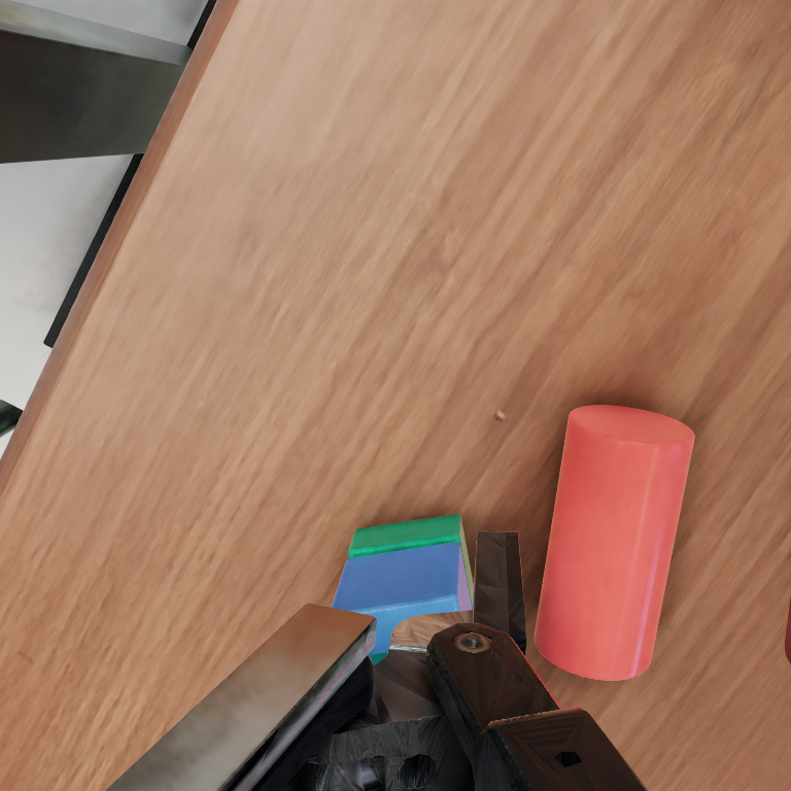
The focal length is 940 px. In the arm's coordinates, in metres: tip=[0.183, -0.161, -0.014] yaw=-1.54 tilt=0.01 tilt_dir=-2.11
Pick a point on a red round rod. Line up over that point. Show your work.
Red round rod: pixel (622, 549)
Spot straight below the gripper: (614, 490)
Error right in the picture ≈ 0.004 m
Error up in the picture ≈ -0.014 m
Picture right, in the arm's axes = (cos(yaw), sin(yaw)) = (cos(-1.54), sin(-1.54)) = (0.031, -1.000)
Picture up, in the arm's axes = (-sin(yaw), cos(yaw)) = (1.000, 0.031)
Move = error right × picture right + error up × picture up = 0.004 × (0.031, -1.000) + (-0.014) × (1.000, 0.031) = (-0.014, -0.004) m
Target = tip + move = (0.183, -0.161) + (-0.014, -0.004) = (0.169, -0.165) m
Distance to move = √((-0.014)² + (-0.004)²) = 0.015 m
Lined up before moving (within 0.02 m)? 0.015 < 0.02, so yes
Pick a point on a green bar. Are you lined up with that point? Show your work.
Green bar: pixel (433, 528)
Spot straight below the gripper: (614, 490)
Error right in the picture ≈ -0.042 m
Error up in the picture ≈ -0.021 m
Picture right, in the arm's axes = (cos(yaw), sin(yaw)) = (cos(-1.54), sin(-1.54)) = (0.031, -1.000)
Picture up, in the arm's axes = (-sin(yaw), cos(yaw)) = (1.000, 0.031)
Move = error right × picture right + error up × picture up = -0.042 × (0.031, -1.000) + (-0.021) × (1.000, 0.031) = (-0.022, 0.041) m
Target = tip + move = (0.183, -0.161) + (-0.022, 0.041) = (0.161, -0.120) m
Distance to move = √((-0.022)² + 0.041²) = 0.047 m
Lined up (within 0.02 m)? 0.047 ≥ 0.02, so no
